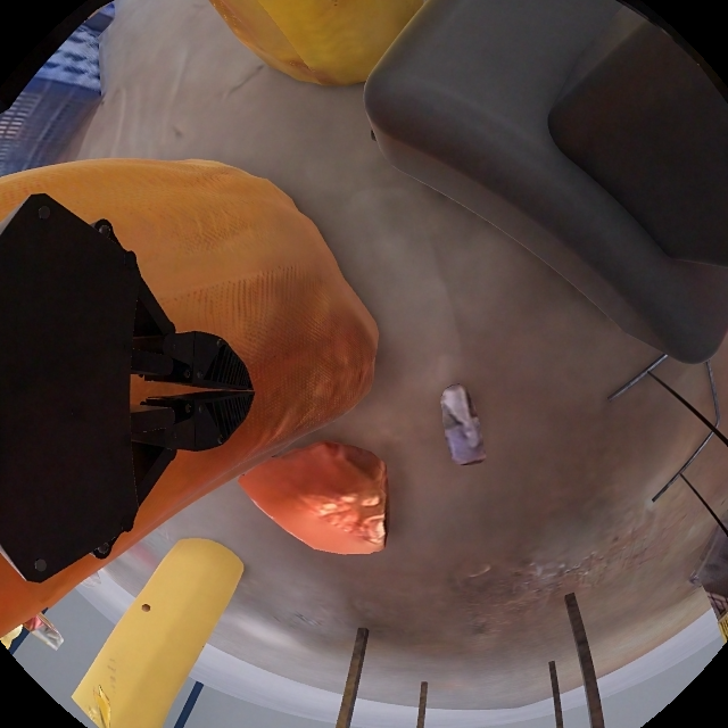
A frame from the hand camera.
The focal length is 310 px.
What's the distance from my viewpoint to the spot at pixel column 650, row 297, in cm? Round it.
Around 20 cm.
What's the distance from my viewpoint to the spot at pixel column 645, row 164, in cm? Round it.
Around 11 cm.
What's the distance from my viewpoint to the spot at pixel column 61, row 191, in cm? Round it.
Around 10 cm.
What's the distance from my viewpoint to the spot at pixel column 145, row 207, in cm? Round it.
Around 15 cm.
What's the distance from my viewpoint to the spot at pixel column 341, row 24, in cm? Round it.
Around 21 cm.
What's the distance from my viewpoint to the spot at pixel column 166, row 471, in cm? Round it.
Around 15 cm.
